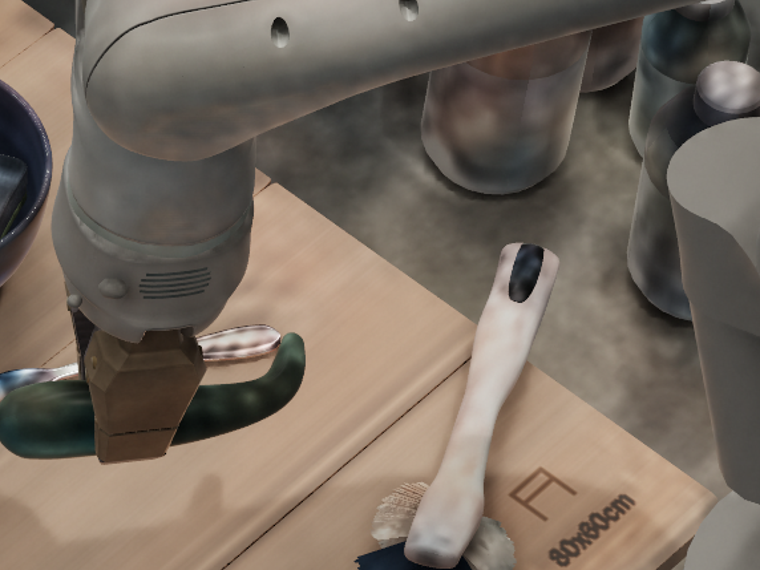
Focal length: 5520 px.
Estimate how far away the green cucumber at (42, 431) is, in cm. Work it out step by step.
True size ≈ 3.5 cm
Edges: (40, 382), (44, 459)
Apparent size = √((44 − 40)² + (459 − 382)²) = 77 px
Depth = focal length × true size / apparent size = 5520 × 3.5 / 77 = 250.9 cm
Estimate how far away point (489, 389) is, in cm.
267.2
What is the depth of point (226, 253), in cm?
239.8
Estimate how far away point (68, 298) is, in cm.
241.4
